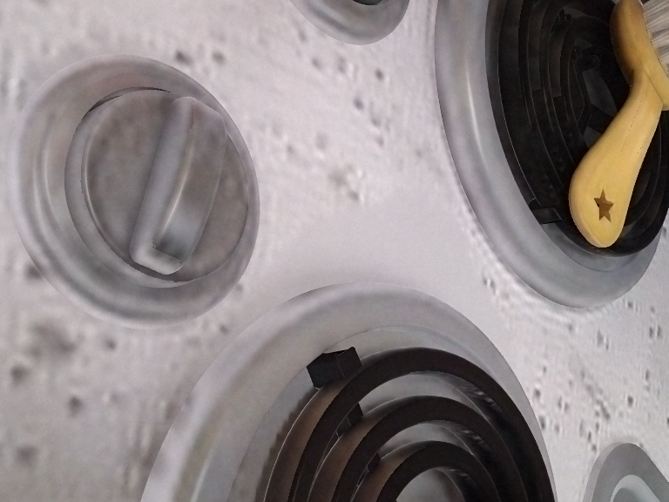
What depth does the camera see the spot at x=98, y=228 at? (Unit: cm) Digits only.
14.0

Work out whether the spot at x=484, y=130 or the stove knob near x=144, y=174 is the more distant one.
spot at x=484, y=130

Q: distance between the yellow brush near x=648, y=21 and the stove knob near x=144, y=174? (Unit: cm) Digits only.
19.0

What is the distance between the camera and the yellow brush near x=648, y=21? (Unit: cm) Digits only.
26.3

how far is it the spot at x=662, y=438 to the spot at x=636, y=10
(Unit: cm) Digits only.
15.6

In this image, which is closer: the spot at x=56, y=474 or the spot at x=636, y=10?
spot at x=56, y=474

